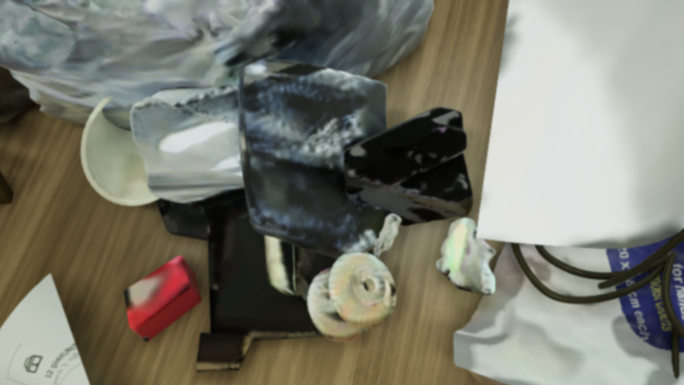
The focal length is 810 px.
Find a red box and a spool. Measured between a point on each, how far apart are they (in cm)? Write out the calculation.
Red box: at (145, 310), depth ≈ 57.8 cm
Spool: at (359, 281), depth ≈ 56.0 cm
Difference across the image ≈ 15.4 cm
Depth difference = 57.8 - 56.0 = 1.8 cm
Distance = sqrt(difference across the image^2 + depth difference^2) = sqrt(15.4^2 + 1.8^2) = 15.5 cm
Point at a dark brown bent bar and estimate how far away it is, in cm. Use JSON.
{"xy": [5, 192], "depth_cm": 64.8}
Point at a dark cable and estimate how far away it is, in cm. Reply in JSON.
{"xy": [666, 265], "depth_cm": 57.2}
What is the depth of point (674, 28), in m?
0.57
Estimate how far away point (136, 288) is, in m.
0.59
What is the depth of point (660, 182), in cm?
53.4
